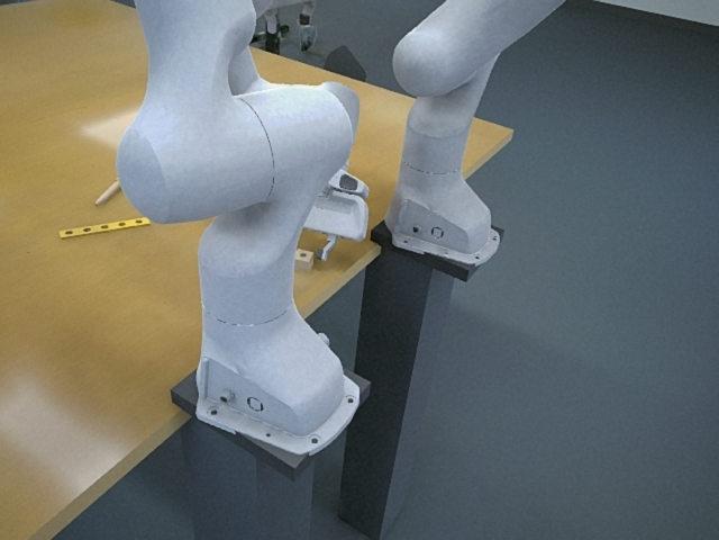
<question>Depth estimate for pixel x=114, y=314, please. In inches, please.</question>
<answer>roughly 36.5 in</answer>
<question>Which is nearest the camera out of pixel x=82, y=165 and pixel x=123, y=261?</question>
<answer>pixel x=123, y=261</answer>
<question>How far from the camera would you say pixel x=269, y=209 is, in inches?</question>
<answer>roughly 25.7 in</answer>
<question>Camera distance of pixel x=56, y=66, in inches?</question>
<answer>roughly 68.1 in</answer>
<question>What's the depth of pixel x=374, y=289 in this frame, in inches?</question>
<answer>roughly 48.5 in</answer>
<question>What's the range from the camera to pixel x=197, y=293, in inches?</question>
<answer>roughly 38.8 in</answer>
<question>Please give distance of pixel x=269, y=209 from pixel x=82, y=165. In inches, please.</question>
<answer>roughly 32.2 in</answer>
